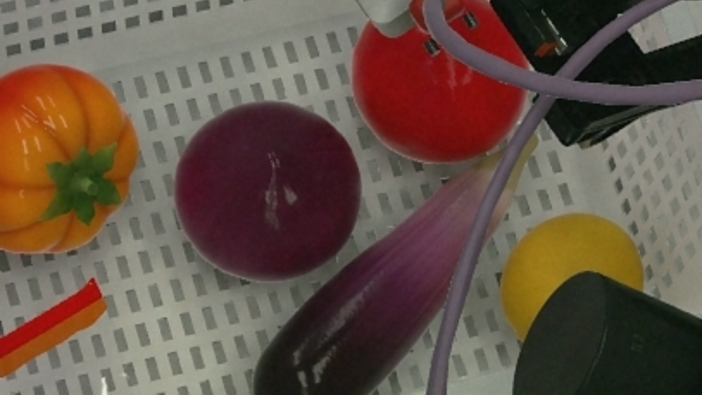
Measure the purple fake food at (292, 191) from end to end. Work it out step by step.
Actual span ~ 7.8 cm
Endpoints: (174, 191), (361, 191)
Span in the image = 361 - 174 = 187 px
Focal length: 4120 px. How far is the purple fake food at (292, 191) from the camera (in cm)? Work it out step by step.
Depth = focal length * actual span / span in the image = 4120 * 7.8 / 187 = 171.9 cm
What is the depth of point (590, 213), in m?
1.776
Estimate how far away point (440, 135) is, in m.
1.729
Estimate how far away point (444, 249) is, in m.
1.722
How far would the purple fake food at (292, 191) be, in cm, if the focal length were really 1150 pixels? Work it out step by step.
Depth = focal length * actual span / span in the image = 1150 * 7.8 / 187 = 48.0 cm
